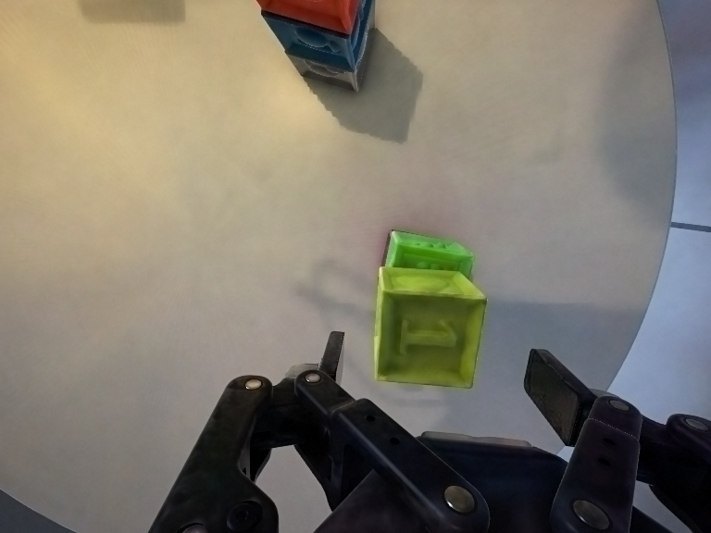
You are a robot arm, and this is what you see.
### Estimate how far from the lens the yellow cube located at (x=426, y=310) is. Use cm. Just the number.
17.2

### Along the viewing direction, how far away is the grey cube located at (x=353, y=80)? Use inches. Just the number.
10.2

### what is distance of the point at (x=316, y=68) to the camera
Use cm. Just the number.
26.4

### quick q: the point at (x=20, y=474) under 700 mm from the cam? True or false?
true

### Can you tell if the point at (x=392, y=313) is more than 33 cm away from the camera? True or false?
false

